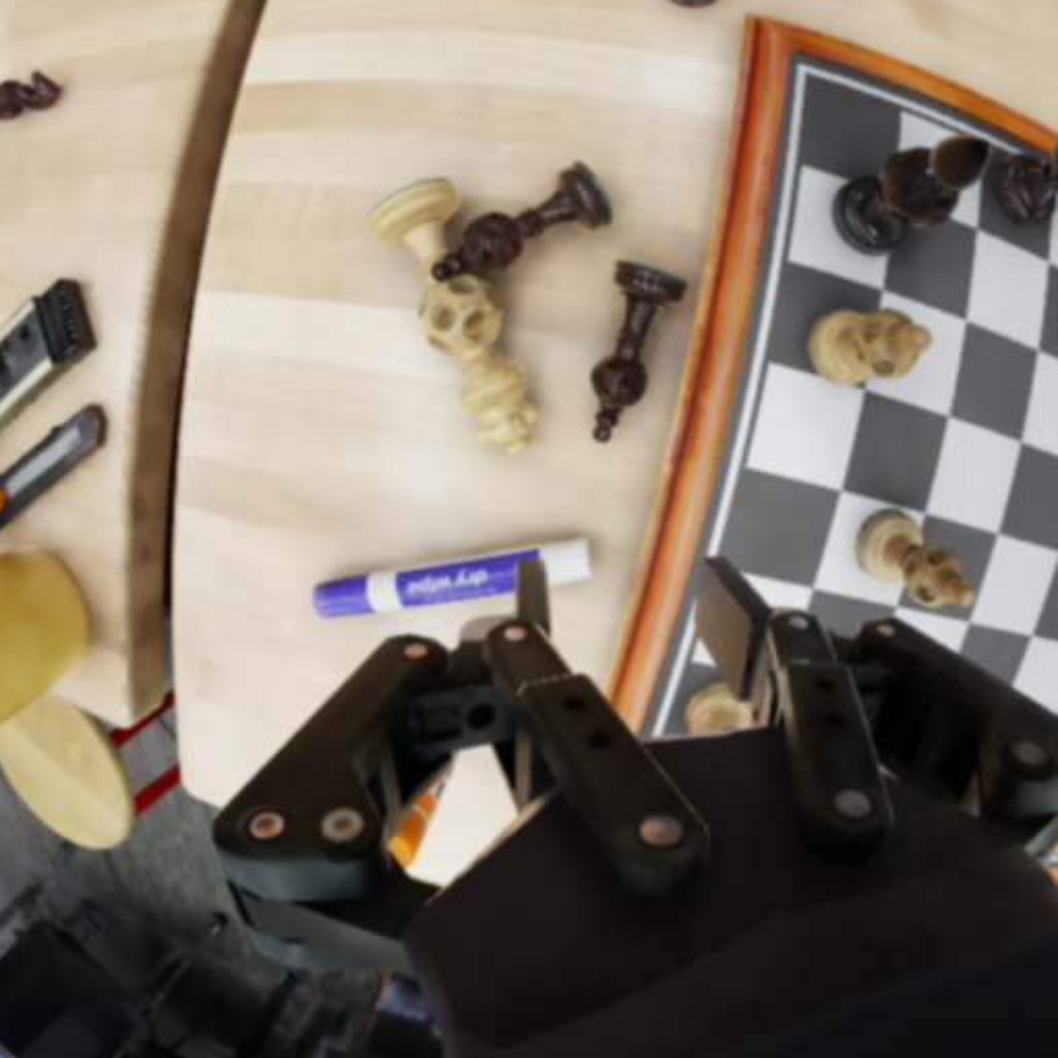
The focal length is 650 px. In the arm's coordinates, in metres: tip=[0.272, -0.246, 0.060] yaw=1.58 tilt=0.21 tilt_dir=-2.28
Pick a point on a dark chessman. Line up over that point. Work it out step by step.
Dark chessman: pixel (628, 384)
Going straight down, the gripper lands at: (618, 516)
Offset right in the image ≈ 0.003 m
Offset up in the image ≈ 0.053 m
Image right, in the arm's axes = (cos(yaw), sin(yaw)) = (cos(1.58), sin(1.58)) = (-0.009, 1.000)
Image up, in the arm's axes = (-sin(yaw), cos(yaw)) = (-1.000, -0.009)
Move = offset right × image right + offset up × image up = 0.003 × (-0.009, 1.000) + 0.053 × (-1.000, -0.009) = (-0.053, 0.003) m
Target = tip + move = (0.272, -0.246) + (-0.053, 0.003) = (0.219, -0.243) m
Length of the move = √((-0.053)² + 0.003²) = 0.053 m
Lined up before moving (within 0.02 m)? 0.053 ≥ 0.02, so no
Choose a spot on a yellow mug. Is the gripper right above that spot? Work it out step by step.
Yellow mug: pixel (9, 630)
Going straight down, the gripper lands at: (618, 516)
Offset right in the image ≈ -0.284 m
Offset up in the image ≈ -0.052 m
Image right, in the arm's axes = (cos(yaw), sin(yaw)) = (cos(1.58), sin(1.58)) = (-0.009, 1.000)
Image up, in the arm's axes = (-sin(yaw), cos(yaw)) = (-1.000, -0.009)
Move = offset right × image right + offset up × image up = -0.284 × (-0.009, 1.000) + (-0.052) × (-1.000, -0.009) = (0.055, -0.284) m
Target = tip + move = (0.272, -0.246) + (0.055, -0.284) = (0.327, -0.530) m
Length of the move = √(0.055² + (-0.284)²) = 0.289 m
Lined up (within 0.02 m)? 0.289 ≥ 0.02, so no
